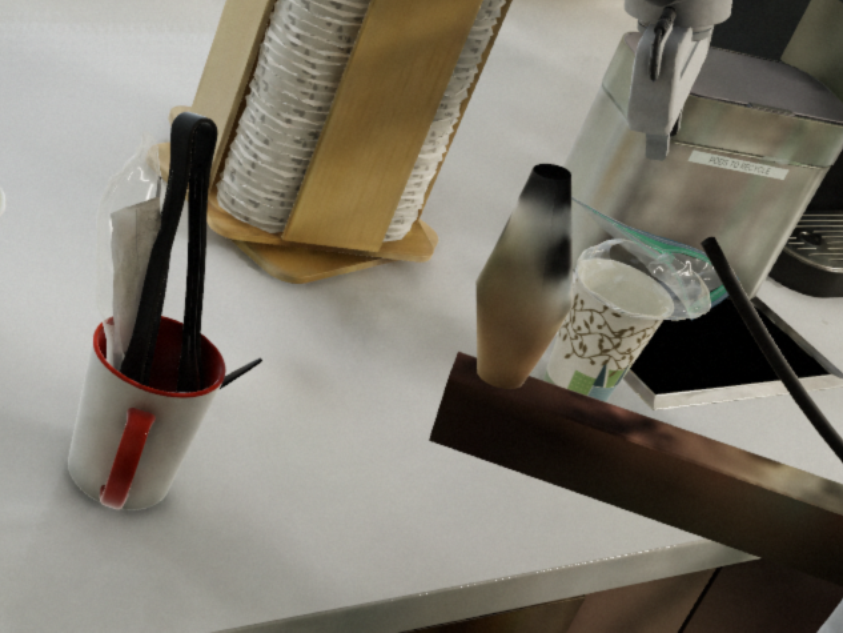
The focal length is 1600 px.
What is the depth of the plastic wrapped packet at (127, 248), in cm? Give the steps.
Actual span ≈ 3.7 cm
Edges: (96, 239), (150, 256)
Span in pixels = √((150 - 96)² + (256 - 239)²) = 57 px
Distance from the camera = focal length × actual span / span in pixels = 1600 × 3.7 / 57 = 103.9 cm
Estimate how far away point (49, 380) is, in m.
1.187
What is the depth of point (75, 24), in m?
1.722
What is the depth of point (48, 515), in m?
1.065
